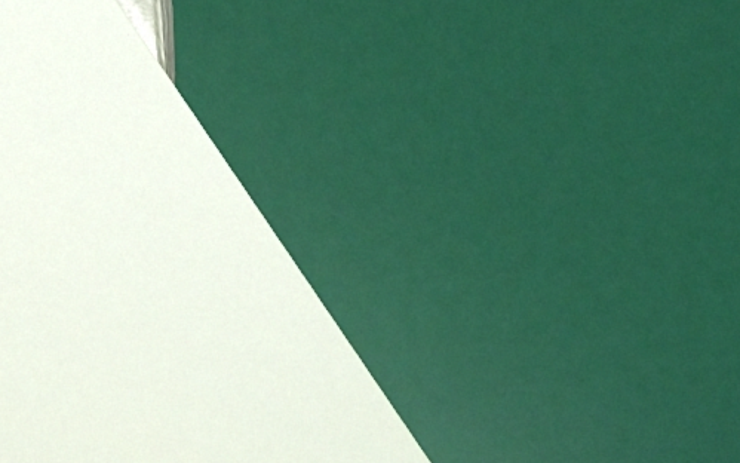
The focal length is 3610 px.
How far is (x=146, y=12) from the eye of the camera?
47.41 inches

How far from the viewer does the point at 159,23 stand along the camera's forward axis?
120.8 centimetres

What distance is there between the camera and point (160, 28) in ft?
3.96

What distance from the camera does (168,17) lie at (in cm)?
123.0

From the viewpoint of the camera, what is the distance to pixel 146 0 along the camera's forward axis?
1.21 m
